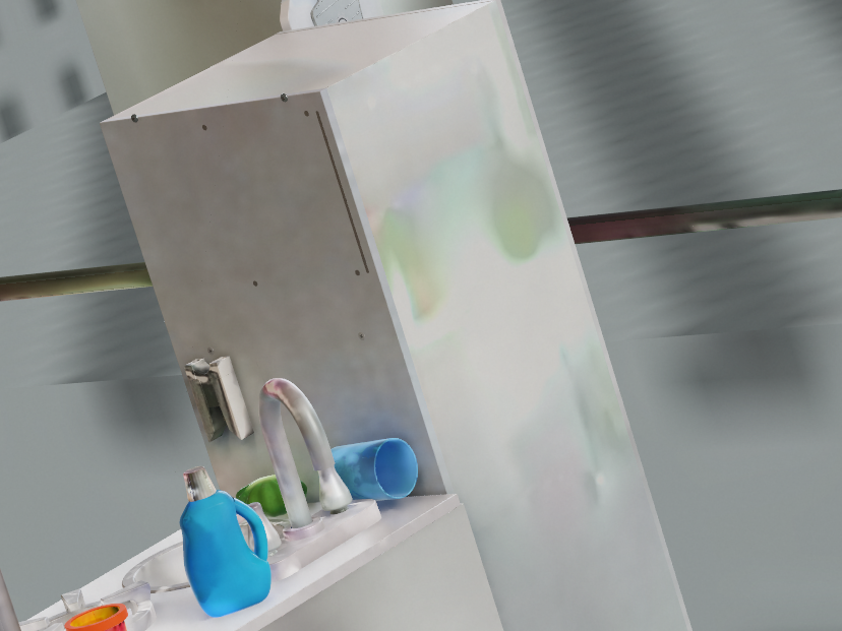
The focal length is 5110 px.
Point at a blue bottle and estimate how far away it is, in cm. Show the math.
Pixel: (233, 574)
Edges: (218, 489), (233, 612)
Size in the image = sqrt((233 - 218)**2 + (612 - 489)**2) = 124 px
True size ~ 10.6 cm
Depth = focal length * true size / size in the image = 5110 * 10.6 / 124 = 436.8 cm
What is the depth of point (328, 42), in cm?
463.9
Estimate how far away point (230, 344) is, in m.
4.617
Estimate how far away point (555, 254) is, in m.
4.623
